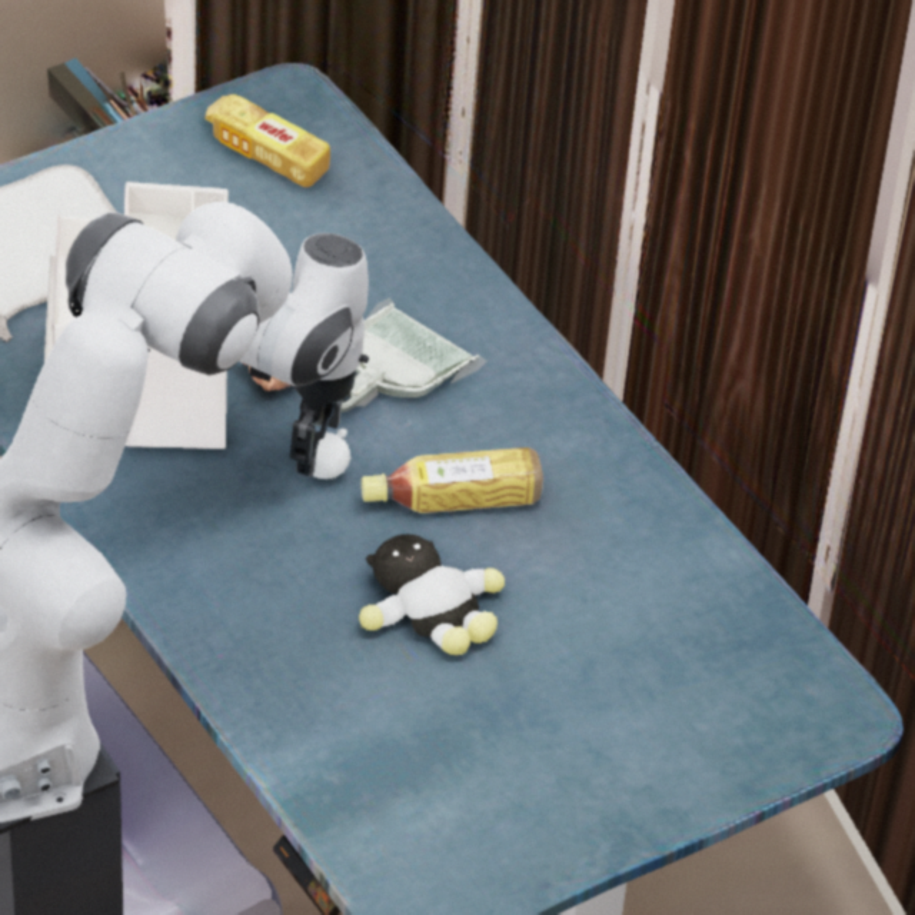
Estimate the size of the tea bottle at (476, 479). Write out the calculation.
Actual span ≈ 18.8 cm
Endpoints: (387, 487), (543, 474)
Span in pixels = √((543 − 387)² + (487 − 474)²) = 157 px
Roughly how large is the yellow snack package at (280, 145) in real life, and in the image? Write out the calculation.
Actual span ≈ 19.0 cm
Endpoints: (207, 107), (327, 170)
Span in pixels = √((327 − 207)² + (170 − 107)²) = 136 px
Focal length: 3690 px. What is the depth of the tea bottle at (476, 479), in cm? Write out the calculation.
Distance = focal length × actual span / span in pixels = 3690 × 18.8 / 157 = 441.9 cm
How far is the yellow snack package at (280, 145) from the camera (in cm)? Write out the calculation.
Distance = focal length × actual span / span in pixels = 3690 × 19.0 / 136 = 515.5 cm
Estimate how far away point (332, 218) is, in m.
4.823
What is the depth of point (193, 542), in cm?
442.4
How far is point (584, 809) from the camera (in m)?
4.179
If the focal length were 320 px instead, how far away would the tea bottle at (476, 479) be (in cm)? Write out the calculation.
Distance = focal length × actual span / span in pixels = 320 × 18.8 / 157 = 38.3 cm
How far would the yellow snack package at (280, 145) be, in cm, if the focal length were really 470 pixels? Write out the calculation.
Distance = focal length × actual span / span in pixels = 470 × 19.0 / 136 = 65.7 cm
